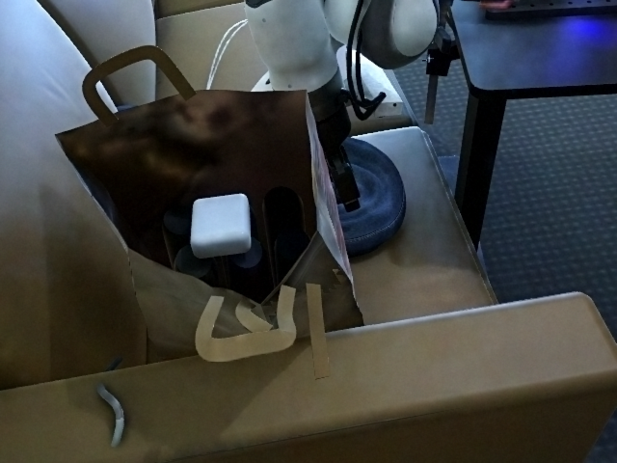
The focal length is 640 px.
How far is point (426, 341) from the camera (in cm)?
60.2
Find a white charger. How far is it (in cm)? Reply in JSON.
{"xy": [232, 230], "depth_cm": 64.4}
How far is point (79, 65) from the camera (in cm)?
93.7
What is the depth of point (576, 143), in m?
1.779
